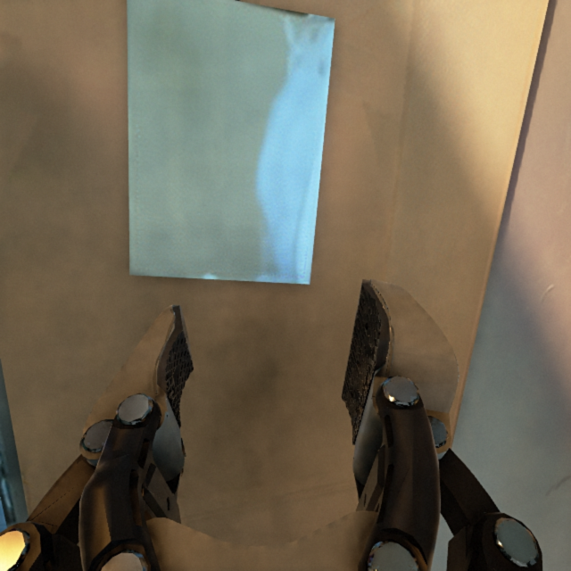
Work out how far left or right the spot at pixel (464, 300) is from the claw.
0.11 m right.
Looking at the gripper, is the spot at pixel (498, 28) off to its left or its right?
Right.
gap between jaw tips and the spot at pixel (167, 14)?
~0.13 m.
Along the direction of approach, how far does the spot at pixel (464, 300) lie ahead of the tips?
~0.05 m.
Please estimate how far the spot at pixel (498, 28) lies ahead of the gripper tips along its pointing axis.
~0.11 m.
